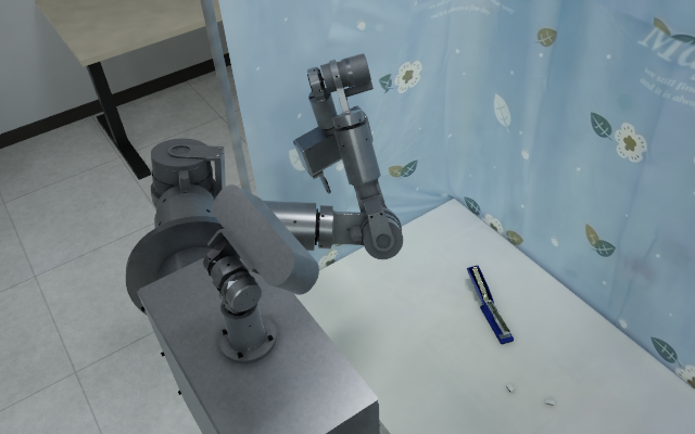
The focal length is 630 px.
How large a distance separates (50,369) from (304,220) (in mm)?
1702

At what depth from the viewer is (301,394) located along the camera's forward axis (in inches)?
28.72

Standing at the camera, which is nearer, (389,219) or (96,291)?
(389,219)

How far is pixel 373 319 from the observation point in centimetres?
162.0

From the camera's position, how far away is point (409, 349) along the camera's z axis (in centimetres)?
154.8

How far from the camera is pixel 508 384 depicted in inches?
57.48

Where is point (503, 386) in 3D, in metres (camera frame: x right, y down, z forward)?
(0.360, 0.393, 1.463)

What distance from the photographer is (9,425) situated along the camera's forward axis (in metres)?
2.271

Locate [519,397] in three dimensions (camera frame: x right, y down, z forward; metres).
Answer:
(0.392, 0.411, 1.442)

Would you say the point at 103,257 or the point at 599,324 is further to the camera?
the point at 103,257

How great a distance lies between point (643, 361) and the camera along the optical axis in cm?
149.3

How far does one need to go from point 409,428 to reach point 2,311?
2.020m

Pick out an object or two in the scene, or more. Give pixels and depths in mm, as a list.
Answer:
- blue stapler (476,272): 1646 mm

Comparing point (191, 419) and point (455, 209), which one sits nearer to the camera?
point (455, 209)

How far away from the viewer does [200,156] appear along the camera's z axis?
3.815 feet

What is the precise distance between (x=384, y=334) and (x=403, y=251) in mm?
290

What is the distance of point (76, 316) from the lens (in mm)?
2618

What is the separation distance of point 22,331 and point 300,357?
7.308ft
